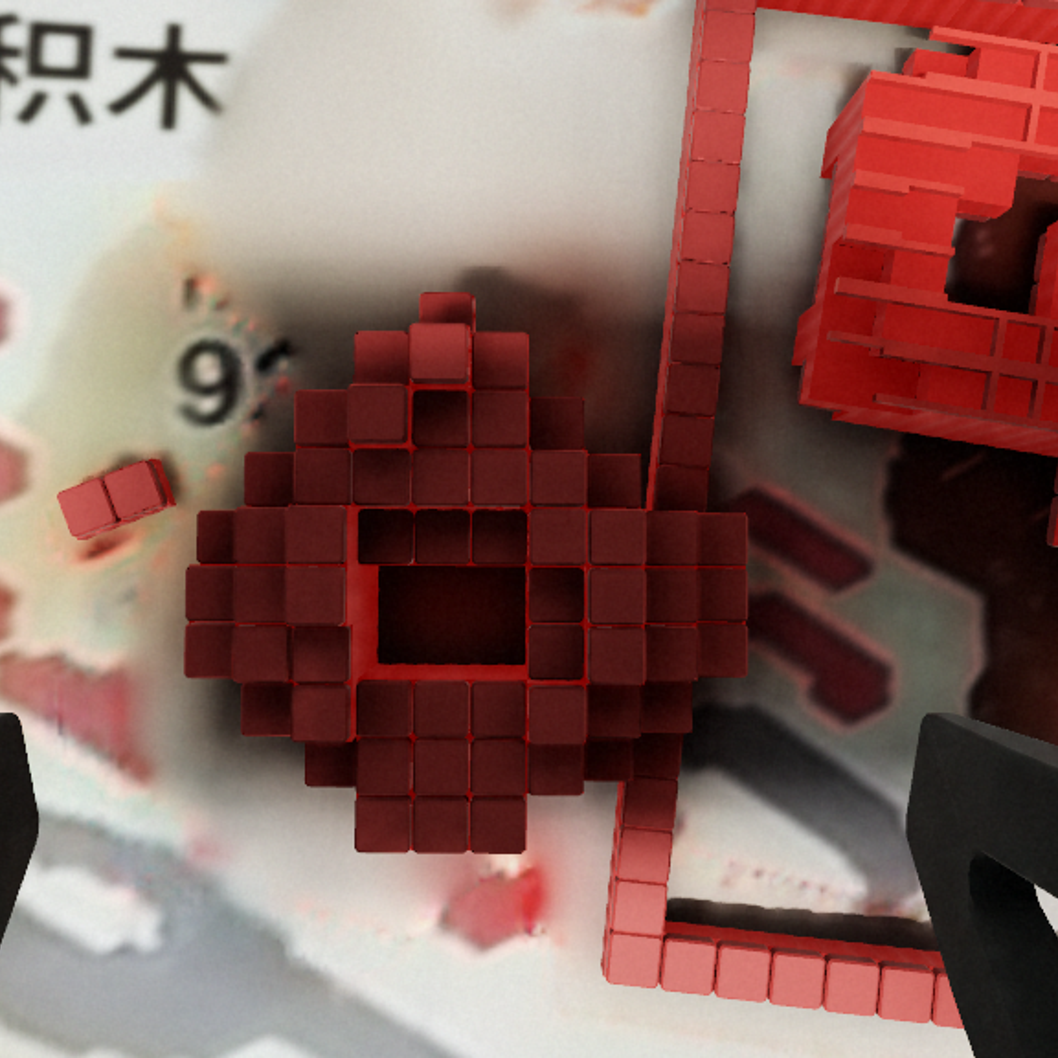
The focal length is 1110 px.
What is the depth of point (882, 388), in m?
0.149
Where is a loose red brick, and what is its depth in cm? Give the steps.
Location: (151, 489)
Edges: (64, 518), (167, 480)
Size in the image = √((167 − 64)² + (518 − 480)²) = 110 px
True size ≈ 1.5 cm
Distance = focal length × true size / size in the image = 1110 × 1.5 / 110 = 15.1 cm
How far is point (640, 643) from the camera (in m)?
0.132
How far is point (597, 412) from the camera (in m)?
0.162
